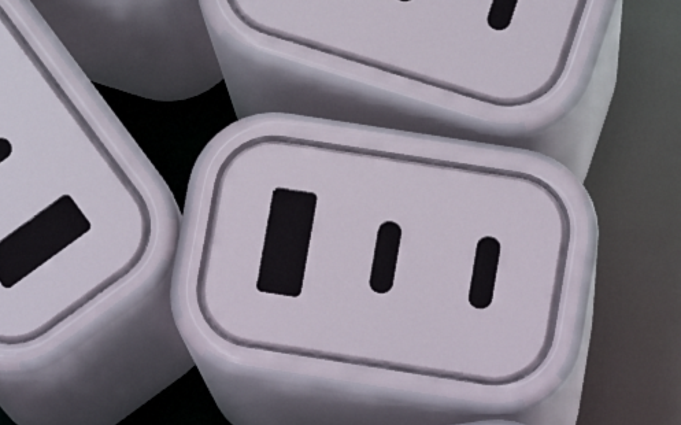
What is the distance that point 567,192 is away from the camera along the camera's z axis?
1.346ft

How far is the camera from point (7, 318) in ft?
1.348

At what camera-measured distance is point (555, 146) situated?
0.424 meters

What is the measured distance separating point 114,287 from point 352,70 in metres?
0.035

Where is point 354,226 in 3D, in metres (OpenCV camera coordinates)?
(0.001, 0.002, 0.411)

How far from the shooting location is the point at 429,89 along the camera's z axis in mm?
413

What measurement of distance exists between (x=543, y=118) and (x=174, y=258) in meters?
0.042

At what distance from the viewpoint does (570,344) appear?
0.407 metres

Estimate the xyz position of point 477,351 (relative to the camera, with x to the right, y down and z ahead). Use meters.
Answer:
(0.015, 0.015, 0.408)

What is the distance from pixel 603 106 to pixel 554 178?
4.3cm

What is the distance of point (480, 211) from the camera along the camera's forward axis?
1.347 ft

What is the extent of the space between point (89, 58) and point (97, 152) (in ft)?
0.138

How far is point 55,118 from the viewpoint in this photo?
415 millimetres

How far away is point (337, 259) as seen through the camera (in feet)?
1.346
